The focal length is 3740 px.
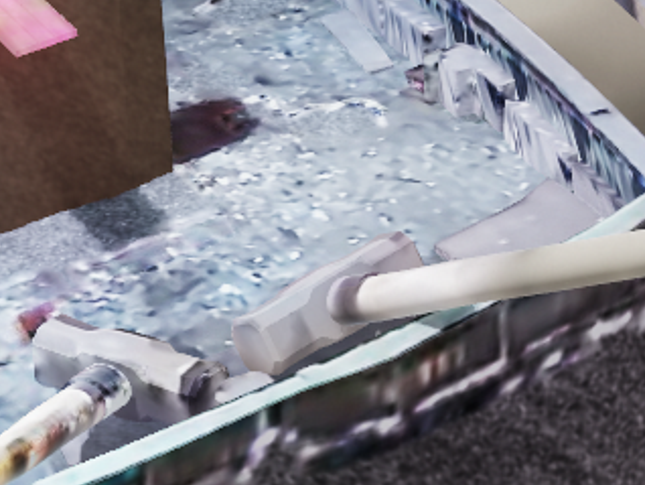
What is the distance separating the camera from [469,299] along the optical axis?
129.37 inches

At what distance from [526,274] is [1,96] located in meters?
0.64

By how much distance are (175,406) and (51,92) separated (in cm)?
42.0

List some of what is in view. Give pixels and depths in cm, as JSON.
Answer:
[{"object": "flat pink bar", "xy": [11, 23], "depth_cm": 349.6}, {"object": "sledgehammer", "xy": [157, 380], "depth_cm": 334.7}]

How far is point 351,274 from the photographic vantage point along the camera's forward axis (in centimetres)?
346.9

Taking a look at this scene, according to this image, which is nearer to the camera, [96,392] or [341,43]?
[96,392]

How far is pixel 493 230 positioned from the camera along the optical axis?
364.2 centimetres

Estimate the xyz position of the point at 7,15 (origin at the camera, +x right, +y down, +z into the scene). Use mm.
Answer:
(-296, -213, 3508)

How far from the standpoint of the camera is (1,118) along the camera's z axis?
11.817 ft

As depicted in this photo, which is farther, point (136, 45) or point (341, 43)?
point (341, 43)

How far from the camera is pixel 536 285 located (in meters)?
3.20

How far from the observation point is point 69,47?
360.2 cm

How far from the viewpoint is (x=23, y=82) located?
11.792 ft

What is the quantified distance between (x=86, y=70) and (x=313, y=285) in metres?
0.35

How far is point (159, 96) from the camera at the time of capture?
12.115 ft

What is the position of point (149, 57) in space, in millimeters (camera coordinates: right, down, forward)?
(-170, -181, 3661)

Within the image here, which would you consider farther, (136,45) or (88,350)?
(136,45)

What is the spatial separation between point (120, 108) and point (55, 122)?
0.231ft
